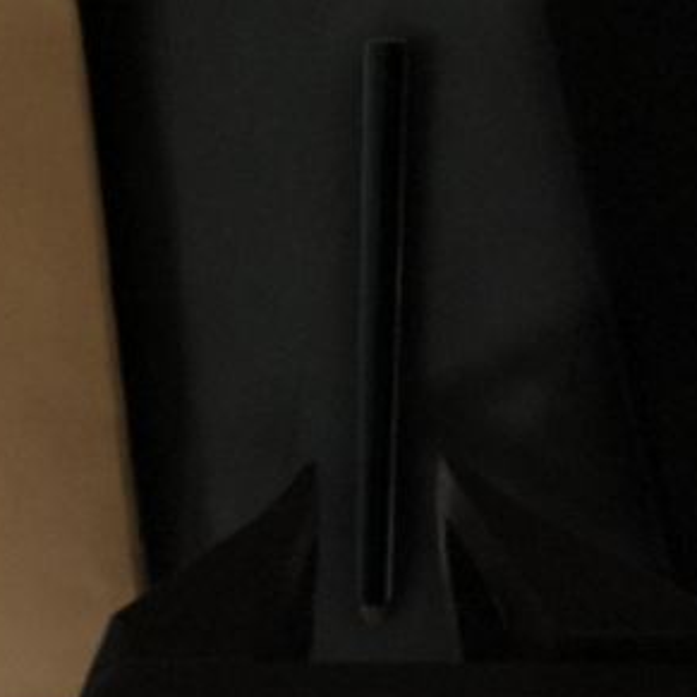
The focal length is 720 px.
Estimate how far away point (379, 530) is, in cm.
18.2
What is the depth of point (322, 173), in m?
0.166
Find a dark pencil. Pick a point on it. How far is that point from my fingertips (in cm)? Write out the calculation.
Where the fingertips would meet: pixel (378, 482), depth ≈ 15.9 cm
Dark pencil: pixel (382, 226), depth ≈ 16.1 cm
Ahead = object depth - fingertip depth = 16.1 - 15.9 = 0.2 cm
Right of the fingertips ≈ 0.1 cm
Down from the fingertips ≈ -5.7 cm
Distance = sqrt(ahead^2 + right^2 + down^2) = sqrt(0.2^2 + 0.1^2 + (-5.7)^2) = 5.7 cm
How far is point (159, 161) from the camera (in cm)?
16.5
